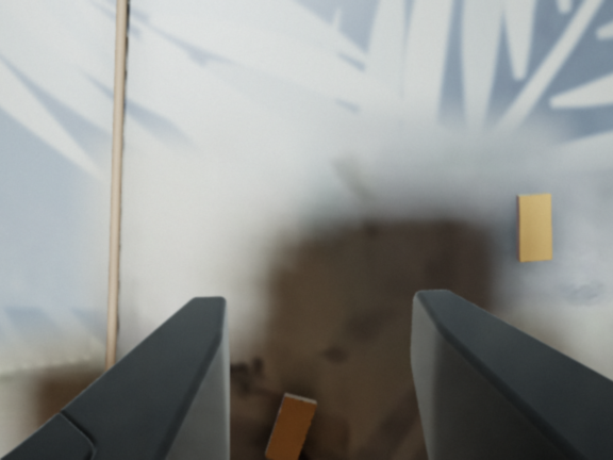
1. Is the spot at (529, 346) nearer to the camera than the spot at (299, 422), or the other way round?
the spot at (529, 346)
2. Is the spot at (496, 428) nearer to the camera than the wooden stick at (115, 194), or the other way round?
the spot at (496, 428)
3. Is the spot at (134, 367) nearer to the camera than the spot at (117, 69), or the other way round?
the spot at (134, 367)
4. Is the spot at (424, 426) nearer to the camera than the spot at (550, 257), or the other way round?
the spot at (424, 426)
